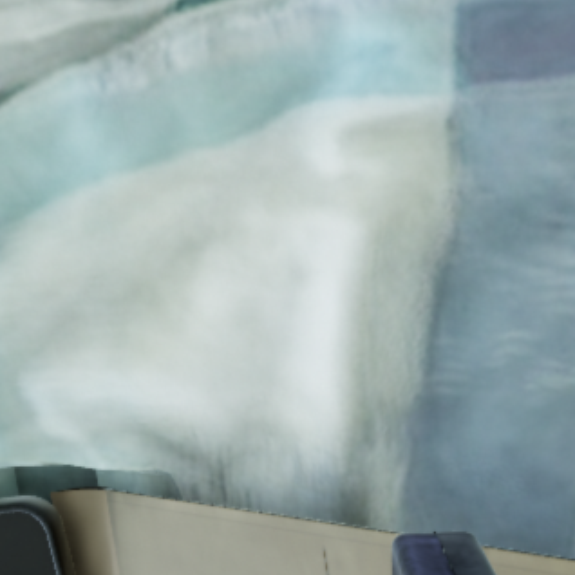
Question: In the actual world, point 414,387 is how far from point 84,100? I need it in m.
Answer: It comes to 0.142 m.

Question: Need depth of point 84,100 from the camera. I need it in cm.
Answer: About 36.0 cm.

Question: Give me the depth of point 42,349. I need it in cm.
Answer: Around 38.1 cm.

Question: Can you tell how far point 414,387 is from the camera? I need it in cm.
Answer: 36.1 cm or so.

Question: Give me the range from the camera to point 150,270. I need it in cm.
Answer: It's roughly 37.1 cm from the lens.

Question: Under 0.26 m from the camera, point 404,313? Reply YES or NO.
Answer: NO

